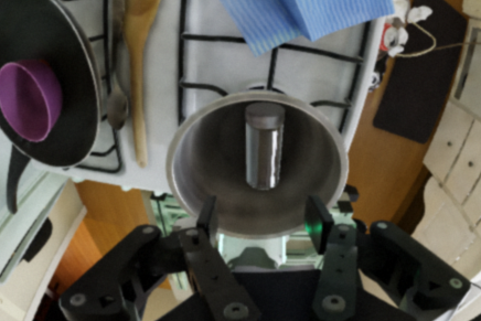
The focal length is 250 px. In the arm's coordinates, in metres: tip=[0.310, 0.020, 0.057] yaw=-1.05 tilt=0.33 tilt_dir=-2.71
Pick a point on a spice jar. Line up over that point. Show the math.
Spice jar: at (259, 143)
Spot straight below the gripper: (258, 126)
Gap right in the picture ~ 0.002 m
Gap up in the picture ~ -0.021 m
Picture right, in the arm's axes = (cos(yaw), sin(yaw)) = (cos(-1.05), sin(-1.05)) = (0.498, -0.867)
Picture up, in the arm's axes = (-sin(yaw), cos(yaw)) = (0.867, 0.498)
Move = gap right * picture right + gap up * picture up = 0.002 * (0.498, -0.867) + (-0.021) * (0.867, 0.498) = (-0.017, -0.012) m
Goal = tip + move = (0.310, 0.020) + (-0.017, -0.012) = (0.293, 0.008) m
Length of the move = sqrt((-0.017)**2 + (-0.012)**2) = 0.021 m
Lined up to begin with (within 0.02 m)? 0.021 >= 0.02, so no
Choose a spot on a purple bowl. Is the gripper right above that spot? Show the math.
Purple bowl: at (32, 100)
Spot straight below the gripper: (258, 126)
Gap right in the picture ~ -0.345 m
Gap up in the picture ~ 0.030 m
Picture right, in the arm's axes = (cos(yaw), sin(yaw)) = (cos(-1.05), sin(-1.05)) = (0.498, -0.867)
Picture up, in the arm's axes = (-sin(yaw), cos(yaw)) = (0.867, 0.498)
Move = gap right * picture right + gap up * picture up = -0.345 * (0.498, -0.867) + 0.030 * (0.867, 0.498) = (-0.146, 0.314) m
Goal = tip + move = (0.310, 0.020) + (-0.146, 0.314) = (0.164, 0.334) m
Length of the move = sqrt((-0.146)**2 + 0.314**2) = 0.346 m
Lined up (within 0.02 m)? 0.346 >= 0.02, so no
